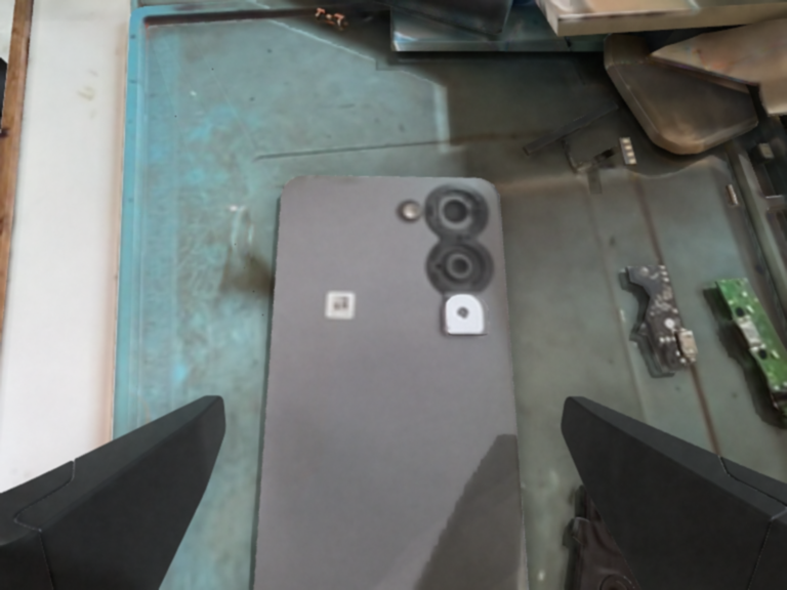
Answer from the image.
axial distance tip to the dark brown cover near x=699, y=115	59 mm
fingertip distance (the green circuit board near x=756, y=337)	117 mm
remaining end effector advance to the paper scrap	56 mm
Up/down to aim the gripper at the paper scrap (camera frame)	Up
left/right shift for the thin dark strip	Right: 61 mm
